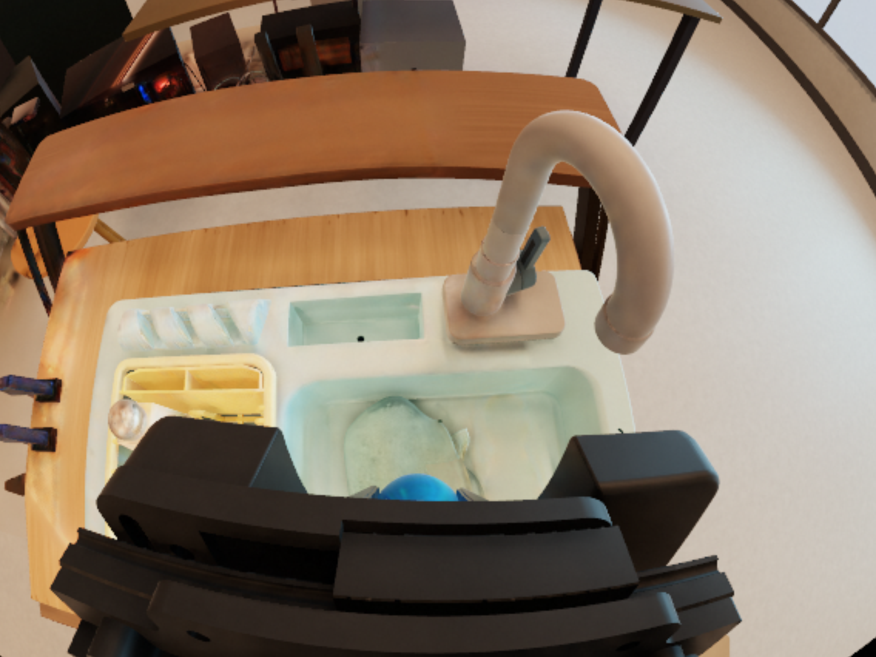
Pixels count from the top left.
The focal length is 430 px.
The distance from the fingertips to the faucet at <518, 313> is 6.3 inches.
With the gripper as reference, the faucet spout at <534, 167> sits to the right.
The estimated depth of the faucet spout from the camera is 6.2 inches.
